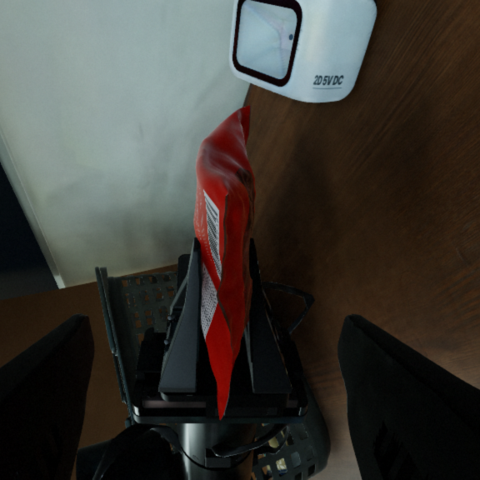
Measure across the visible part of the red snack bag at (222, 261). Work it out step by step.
Real span ≈ 15.1 cm
Endpoints: (217, 407), (227, 116)
Span in pixels = √((227 - 217)² + (407 - 116)²) = 291 px
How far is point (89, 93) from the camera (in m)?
0.478
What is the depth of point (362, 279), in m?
0.395
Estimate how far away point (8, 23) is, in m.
0.377
